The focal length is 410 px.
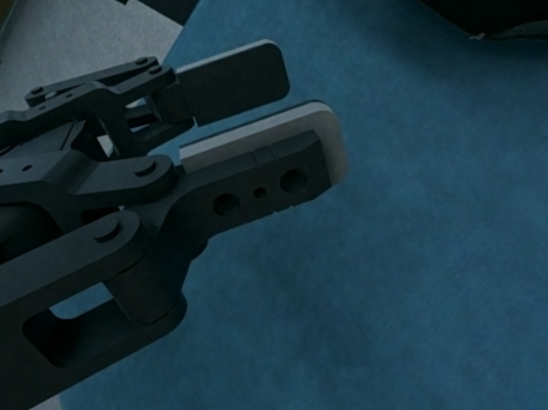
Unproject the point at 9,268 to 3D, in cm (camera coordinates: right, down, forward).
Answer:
(-4.8, 1.1, 7.4)

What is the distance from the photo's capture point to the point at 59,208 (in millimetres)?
92

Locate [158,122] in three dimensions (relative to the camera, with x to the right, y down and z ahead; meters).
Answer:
(-0.046, -0.033, 0.154)

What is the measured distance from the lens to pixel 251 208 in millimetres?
94

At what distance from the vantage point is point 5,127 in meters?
0.118

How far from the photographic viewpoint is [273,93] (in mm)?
148

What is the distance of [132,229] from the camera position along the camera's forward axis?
0.242ft

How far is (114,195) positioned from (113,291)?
0.021m

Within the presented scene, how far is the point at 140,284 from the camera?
76mm

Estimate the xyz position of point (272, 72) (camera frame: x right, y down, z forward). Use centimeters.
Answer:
(-0.1, -4.9, 14.3)

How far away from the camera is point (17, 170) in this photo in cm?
9.4

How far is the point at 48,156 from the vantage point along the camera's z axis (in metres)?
0.096

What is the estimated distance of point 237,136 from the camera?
91 mm
